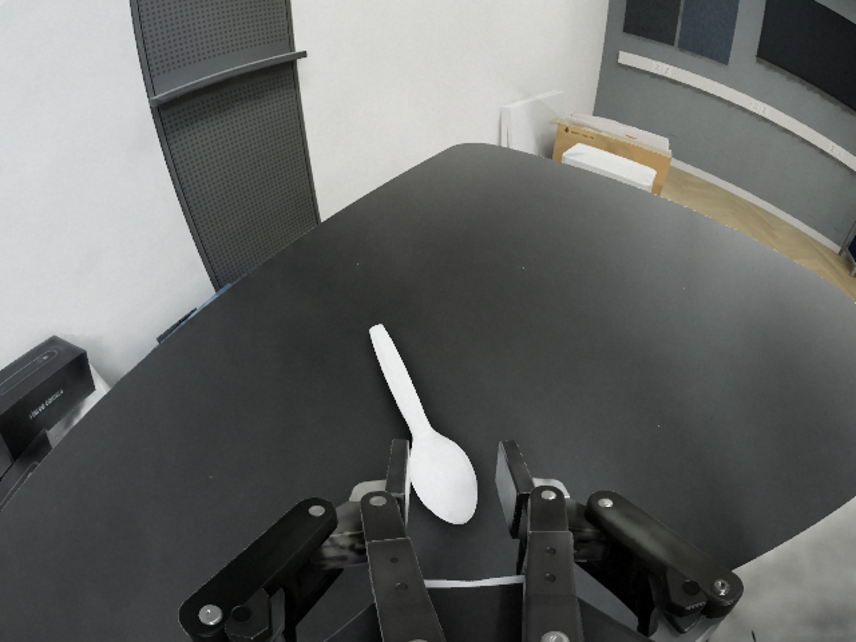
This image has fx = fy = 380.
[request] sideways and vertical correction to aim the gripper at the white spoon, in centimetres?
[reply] 0.3 centimeters right and 3.2 centimeters down to line up with the white spoon.
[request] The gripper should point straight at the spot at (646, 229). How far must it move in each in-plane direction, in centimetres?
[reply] Go 23.5 centimeters right and 11.8 centimeters up.
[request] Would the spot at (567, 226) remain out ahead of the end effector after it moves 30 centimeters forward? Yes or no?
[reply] no
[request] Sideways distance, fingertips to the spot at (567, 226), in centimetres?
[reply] Roughly 13.2 centimeters right.
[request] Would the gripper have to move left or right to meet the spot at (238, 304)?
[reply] From what I can see, left.
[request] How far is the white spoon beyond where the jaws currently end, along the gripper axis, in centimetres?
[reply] 1.0 centimeters.
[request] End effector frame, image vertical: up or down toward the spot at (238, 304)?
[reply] Shift up, then it points at the spot at (238, 304).
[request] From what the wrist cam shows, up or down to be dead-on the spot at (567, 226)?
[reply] Nudge it up.
